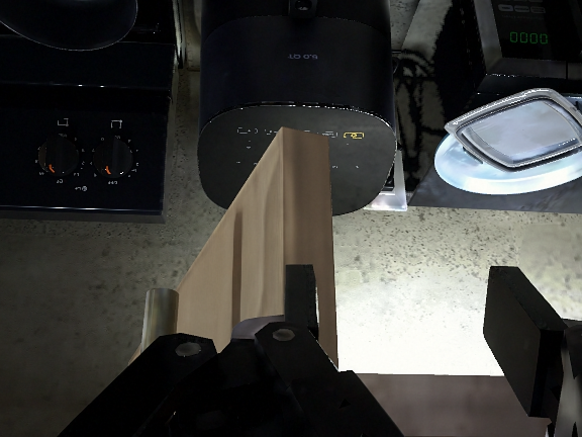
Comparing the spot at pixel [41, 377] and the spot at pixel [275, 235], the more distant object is the spot at pixel [41, 377].
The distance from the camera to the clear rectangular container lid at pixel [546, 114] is 28 in.
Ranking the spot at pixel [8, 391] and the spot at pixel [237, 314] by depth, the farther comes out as the spot at pixel [8, 391].
